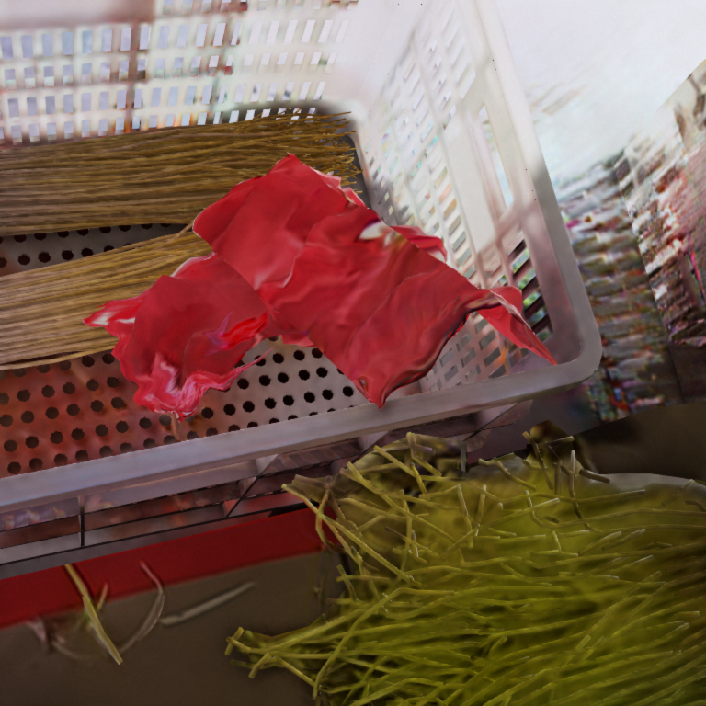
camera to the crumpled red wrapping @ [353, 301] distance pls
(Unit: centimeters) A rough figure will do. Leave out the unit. 74
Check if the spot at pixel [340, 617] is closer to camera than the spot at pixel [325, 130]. yes
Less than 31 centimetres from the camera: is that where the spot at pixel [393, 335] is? no
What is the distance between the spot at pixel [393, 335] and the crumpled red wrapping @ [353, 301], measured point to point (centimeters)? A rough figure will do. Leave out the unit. 6
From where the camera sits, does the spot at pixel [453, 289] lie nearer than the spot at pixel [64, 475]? no
